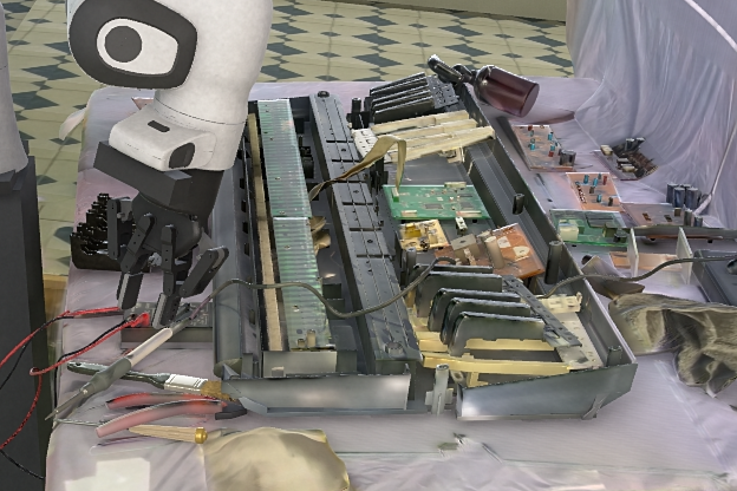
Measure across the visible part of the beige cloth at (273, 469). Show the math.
True size ≈ 11.9 cm
Opposite edges: (205, 473), (344, 465)
Size in the image = √((344 − 205)² + (473 − 465)²) = 139 px
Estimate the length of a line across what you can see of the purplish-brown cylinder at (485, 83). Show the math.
True size ≈ 18.0 cm
Opposite edges: (427, 60), (534, 103)
Size in the image = √((534 − 427)² + (103 − 60)²) = 115 px
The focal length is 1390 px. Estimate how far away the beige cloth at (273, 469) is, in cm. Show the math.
Distance = focal length × true size / size in the image = 1390 × 11.9 / 139 = 119.0 cm
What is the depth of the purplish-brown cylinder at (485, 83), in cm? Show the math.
Distance = focal length × true size / size in the image = 1390 × 18.0 / 115 = 217.6 cm
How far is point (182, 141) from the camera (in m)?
1.23
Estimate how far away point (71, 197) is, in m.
3.10
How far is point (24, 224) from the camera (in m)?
1.88
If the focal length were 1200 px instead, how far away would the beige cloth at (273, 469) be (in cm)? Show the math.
Distance = focal length × true size / size in the image = 1200 × 11.9 / 139 = 102.7 cm
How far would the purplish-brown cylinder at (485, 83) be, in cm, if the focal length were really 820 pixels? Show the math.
Distance = focal length × true size / size in the image = 820 × 18.0 / 115 = 128.3 cm
